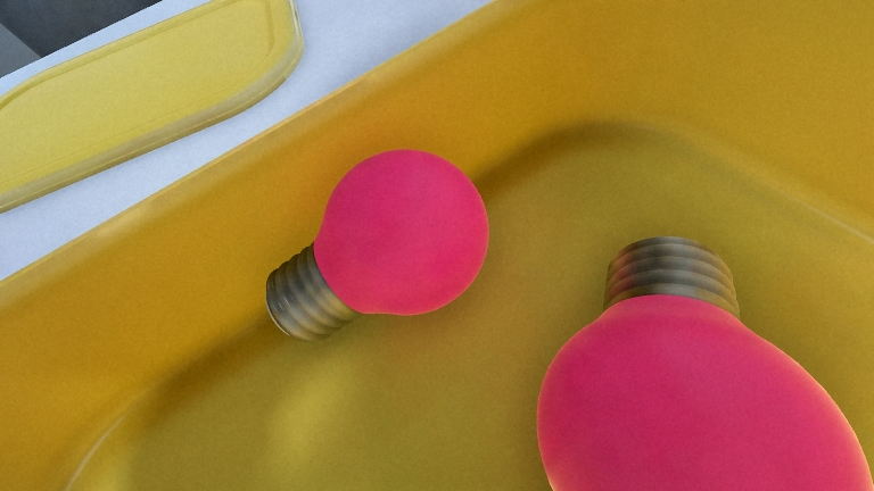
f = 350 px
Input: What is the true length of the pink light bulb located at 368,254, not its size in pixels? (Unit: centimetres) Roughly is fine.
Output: 6
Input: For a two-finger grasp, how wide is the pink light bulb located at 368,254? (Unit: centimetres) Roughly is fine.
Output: 4
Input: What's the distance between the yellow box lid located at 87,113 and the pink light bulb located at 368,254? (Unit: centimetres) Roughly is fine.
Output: 27
